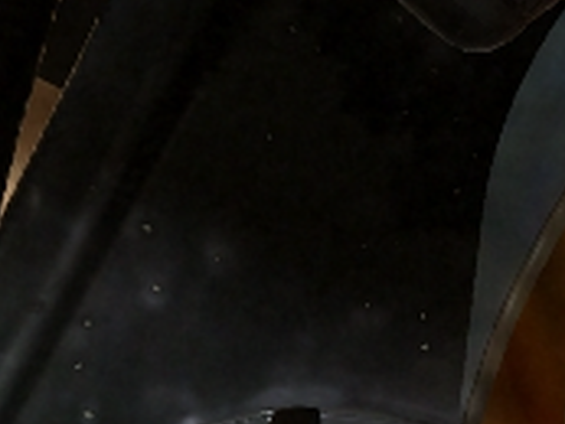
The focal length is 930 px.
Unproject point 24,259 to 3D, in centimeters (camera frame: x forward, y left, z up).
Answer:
(26.6, 6.5, -1.3)

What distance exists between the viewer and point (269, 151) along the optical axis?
0.25 metres

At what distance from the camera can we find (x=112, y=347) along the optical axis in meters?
0.28

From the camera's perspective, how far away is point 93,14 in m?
1.14

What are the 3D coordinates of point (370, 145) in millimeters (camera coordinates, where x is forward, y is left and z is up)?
(243, -23, 17)

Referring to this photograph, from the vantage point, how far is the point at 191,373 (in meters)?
0.28

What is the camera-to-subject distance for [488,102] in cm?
23.2

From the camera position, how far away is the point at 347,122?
0.794 feet

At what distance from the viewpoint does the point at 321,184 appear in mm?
249

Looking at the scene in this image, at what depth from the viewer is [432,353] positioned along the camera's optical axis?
0.26 m

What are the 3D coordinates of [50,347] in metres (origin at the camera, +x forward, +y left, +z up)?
(0.283, 0.063, -0.039)

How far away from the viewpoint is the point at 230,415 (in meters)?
0.28
